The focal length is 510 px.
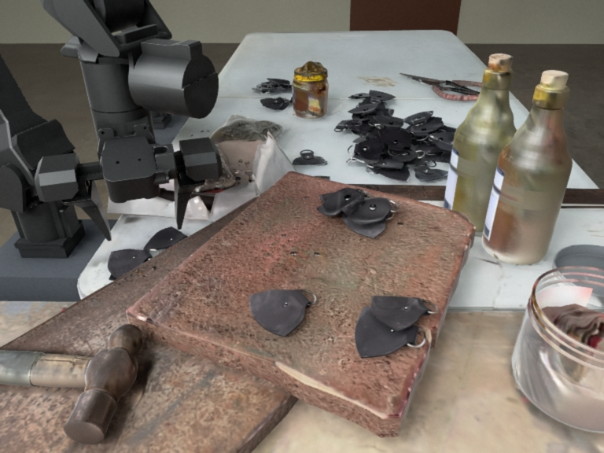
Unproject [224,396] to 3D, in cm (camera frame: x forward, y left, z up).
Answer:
(43.4, 6.5, -14.4)

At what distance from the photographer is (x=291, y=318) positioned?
1.545ft

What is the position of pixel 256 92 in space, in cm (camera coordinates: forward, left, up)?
(125.7, 11.1, 32.8)

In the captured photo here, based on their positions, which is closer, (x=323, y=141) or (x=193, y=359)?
(x=193, y=359)

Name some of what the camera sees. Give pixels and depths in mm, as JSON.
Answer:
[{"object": "corked glass bottle", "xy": [512, 233], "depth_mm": 614}, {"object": "hammer", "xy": [116, 380], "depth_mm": 417}, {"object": "small glass jar", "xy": [308, 103], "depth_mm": 1064}, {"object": "thick reddish-brown slab", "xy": [293, 252], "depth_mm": 562}]

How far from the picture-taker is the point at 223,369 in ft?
1.506

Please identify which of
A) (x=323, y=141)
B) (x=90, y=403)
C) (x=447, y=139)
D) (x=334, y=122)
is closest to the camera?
(x=90, y=403)

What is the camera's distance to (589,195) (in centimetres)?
77.4

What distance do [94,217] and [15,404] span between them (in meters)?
0.206

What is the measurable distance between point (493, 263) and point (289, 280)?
0.277m

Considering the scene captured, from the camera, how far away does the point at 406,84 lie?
4.246 ft

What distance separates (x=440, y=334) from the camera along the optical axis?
1.698ft

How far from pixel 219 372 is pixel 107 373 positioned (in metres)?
0.094

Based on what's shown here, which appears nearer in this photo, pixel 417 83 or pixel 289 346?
pixel 289 346

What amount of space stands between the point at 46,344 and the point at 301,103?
2.398 feet

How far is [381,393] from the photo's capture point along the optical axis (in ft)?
1.333

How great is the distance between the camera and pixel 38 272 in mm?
641

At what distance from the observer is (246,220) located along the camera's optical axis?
61.7 centimetres
